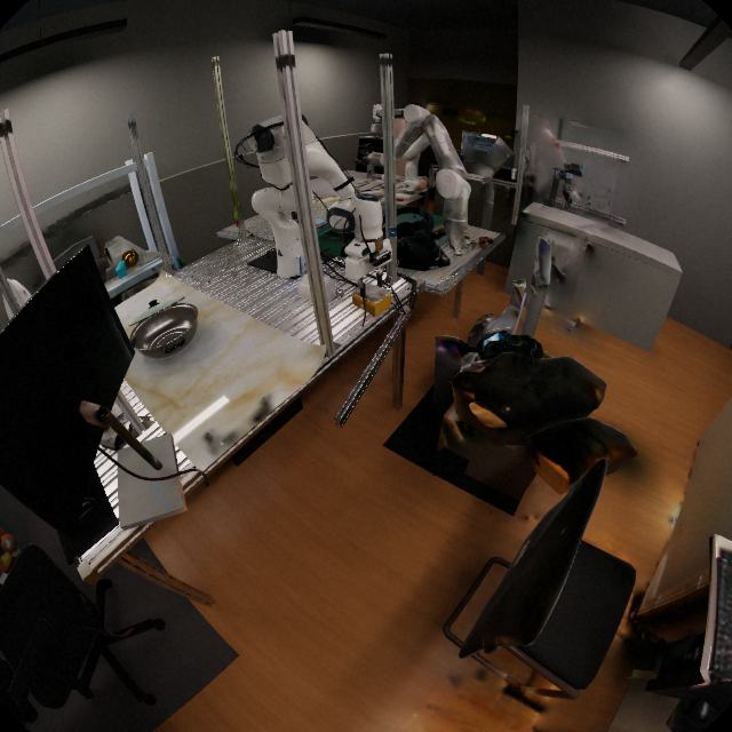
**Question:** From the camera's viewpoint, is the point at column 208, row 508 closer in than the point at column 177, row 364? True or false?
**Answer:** False

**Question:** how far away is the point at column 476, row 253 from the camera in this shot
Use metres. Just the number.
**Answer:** 1.67

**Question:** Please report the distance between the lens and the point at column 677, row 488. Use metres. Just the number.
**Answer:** 1.24

